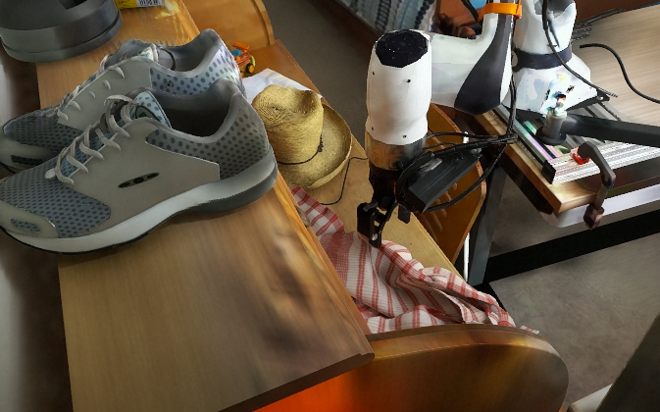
Q: For this image, is the camera closer to the sneaker @ [169, 157] or not, when compared with point [607, 116]? Reply YES or NO.
A: YES
Q: How far into the scene is point [592, 94], counting from the camera?
A: 50.6 inches or so.
Q: What's the as-the-crow-flies distance from point [68, 225] to the sneaker @ [169, 157]?
A: Best guess: 4.2 inches.
Q: So how far away from us is point [472, 201] in this picture?
A: Approximately 44.3 inches.
Q: From this vantage point, how far off is point [377, 183]?
A: Roughly 33.4 inches from the viewpoint.
Q: Along the viewing direction, how far away is point [68, 225]?
A: 19.1 inches or so.
Q: From where this photo was taken, how far away is point [23, 155]?
A: I'd say 21.4 inches.
